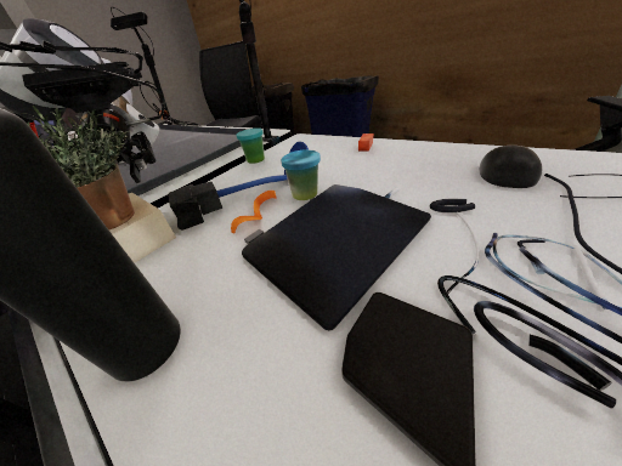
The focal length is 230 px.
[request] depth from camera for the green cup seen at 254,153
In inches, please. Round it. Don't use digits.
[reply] Twenty-four inches.
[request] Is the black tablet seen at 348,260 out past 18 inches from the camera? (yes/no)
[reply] No.
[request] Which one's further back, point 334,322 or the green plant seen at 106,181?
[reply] The green plant seen at 106,181.
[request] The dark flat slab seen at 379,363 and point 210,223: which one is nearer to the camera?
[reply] The dark flat slab seen at 379,363.
